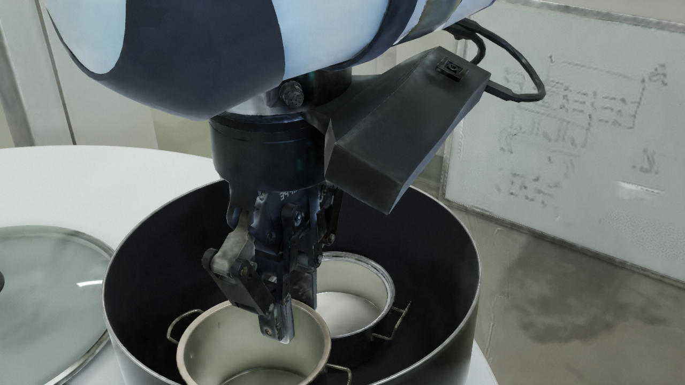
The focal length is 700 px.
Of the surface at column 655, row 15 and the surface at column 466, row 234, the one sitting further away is the surface at column 655, row 15.
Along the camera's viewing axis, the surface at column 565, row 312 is 1.6 m out.
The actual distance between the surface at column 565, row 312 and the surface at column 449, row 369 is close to 1.3 m.
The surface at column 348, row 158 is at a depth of 0.3 m.
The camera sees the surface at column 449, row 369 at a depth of 0.4 m.
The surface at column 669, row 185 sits 1.6 m from the camera.
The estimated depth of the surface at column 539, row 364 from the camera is 1.5 m.
